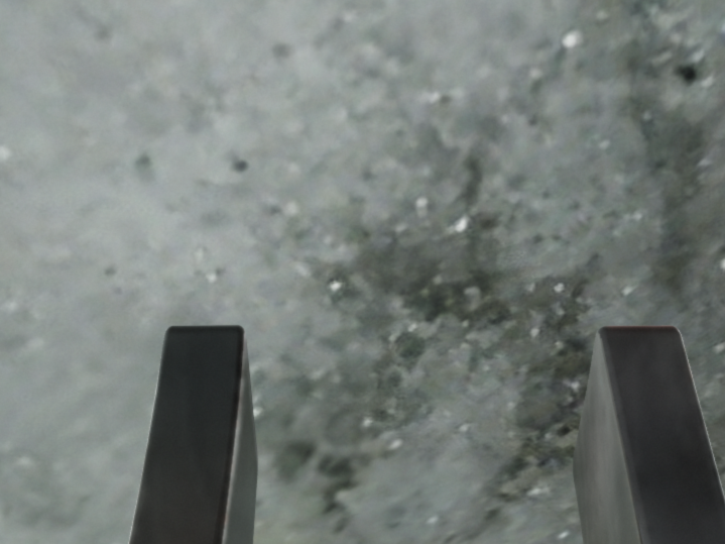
Of pixel (336, 116) and pixel (499, 354), the one nearer the lens is pixel (336, 116).
Of pixel (94, 167) and pixel (437, 284), the one nearer the lens is pixel (94, 167).
Of pixel (721, 241) and pixel (217, 76), the one nearer the lens is pixel (217, 76).
